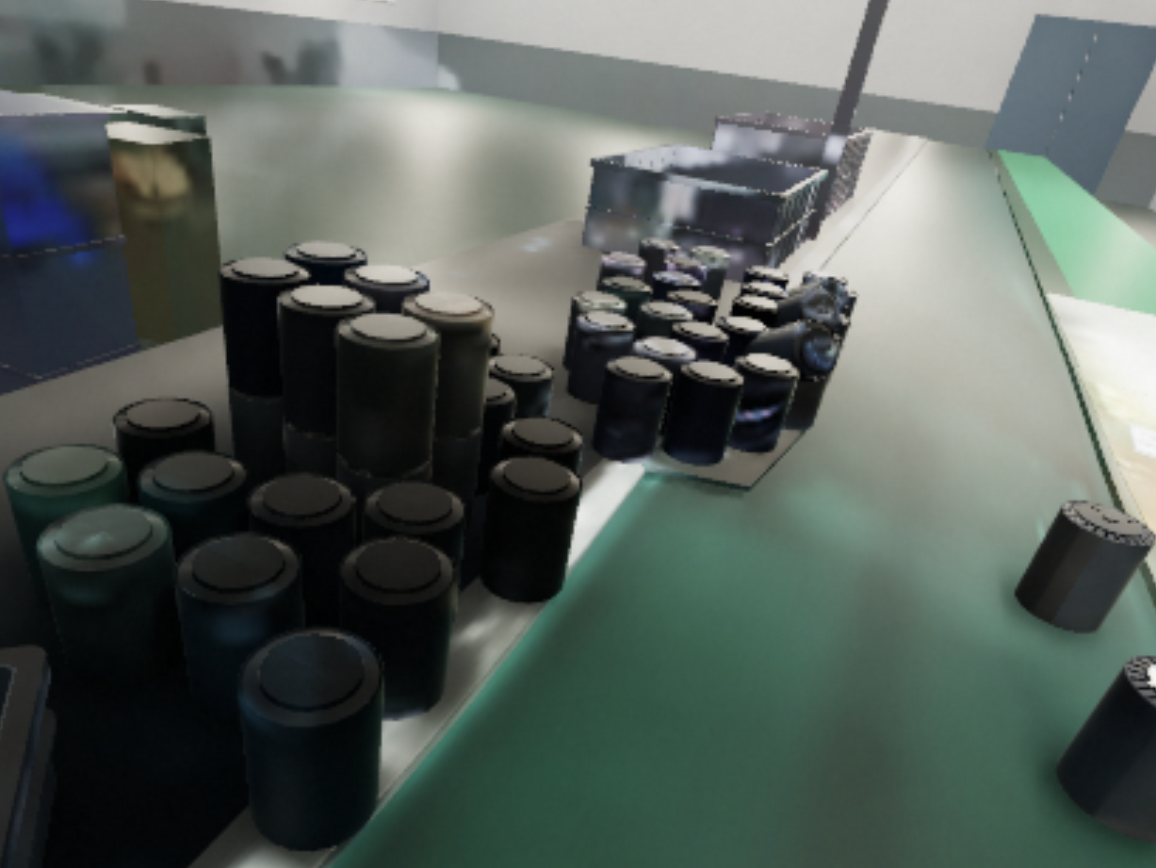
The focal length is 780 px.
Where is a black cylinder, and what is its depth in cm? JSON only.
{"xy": [320, 790], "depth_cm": 32.7}
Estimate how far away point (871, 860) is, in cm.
39.3
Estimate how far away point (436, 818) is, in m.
0.39
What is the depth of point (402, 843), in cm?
37.1
